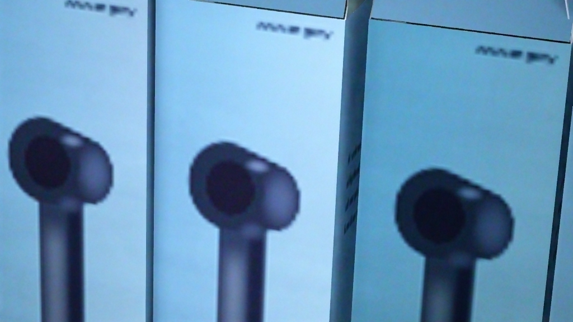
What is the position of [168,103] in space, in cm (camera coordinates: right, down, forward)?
(-4.2, -2.1, 58.3)

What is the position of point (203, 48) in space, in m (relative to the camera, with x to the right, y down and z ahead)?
(-0.029, -0.039, 0.571)

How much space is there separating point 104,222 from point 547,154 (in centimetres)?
16.5

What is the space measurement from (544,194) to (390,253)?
0.06 metres

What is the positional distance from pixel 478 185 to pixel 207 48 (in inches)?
4.13

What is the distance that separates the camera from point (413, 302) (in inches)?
23.06

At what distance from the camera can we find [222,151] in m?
0.58

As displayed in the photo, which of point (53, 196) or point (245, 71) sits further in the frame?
point (53, 196)

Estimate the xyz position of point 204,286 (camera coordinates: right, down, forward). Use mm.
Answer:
(-30, 46, 605)

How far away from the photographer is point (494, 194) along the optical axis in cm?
56.2

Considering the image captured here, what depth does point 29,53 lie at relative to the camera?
58.9 centimetres

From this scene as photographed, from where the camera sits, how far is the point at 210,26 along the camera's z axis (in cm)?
56.7

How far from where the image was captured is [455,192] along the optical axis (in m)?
0.57

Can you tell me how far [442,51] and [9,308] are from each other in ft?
0.66

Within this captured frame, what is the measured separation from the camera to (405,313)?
58.8 cm

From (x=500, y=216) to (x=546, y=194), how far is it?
1.8 centimetres

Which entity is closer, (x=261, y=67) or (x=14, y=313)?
(x=261, y=67)

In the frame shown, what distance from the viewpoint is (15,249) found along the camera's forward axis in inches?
24.43

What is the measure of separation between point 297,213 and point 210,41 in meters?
0.07

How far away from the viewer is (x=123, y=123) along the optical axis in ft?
1.93
